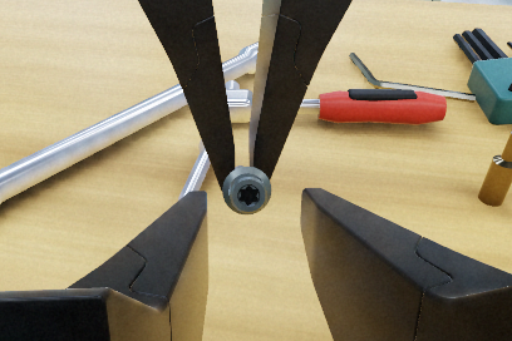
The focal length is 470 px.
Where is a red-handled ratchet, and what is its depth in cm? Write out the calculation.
Position in the image: (418, 110)
Edge pixels: (371, 121), (372, 89)
Apparent size = √((372 - 371)² + (121 - 89)²) = 32 px
True size ≈ 2.0 cm
Distance from the camera = focal length · true size / apparent size = 470 · 2.0 / 32 = 29.4 cm
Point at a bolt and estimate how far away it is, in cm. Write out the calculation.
Position in the image: (246, 182)
Edge pixels: (222, 189), (270, 189)
Apparent size = 270 - 222 = 48 px
True size ≈ 1.3 cm
Distance from the camera = focal length · true size / apparent size = 470 · 1.3 / 48 = 12.7 cm
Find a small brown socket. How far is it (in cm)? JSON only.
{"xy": [491, 184], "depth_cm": 23.5}
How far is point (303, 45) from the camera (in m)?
0.112
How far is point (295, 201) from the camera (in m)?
0.243
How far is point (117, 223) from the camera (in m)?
0.229
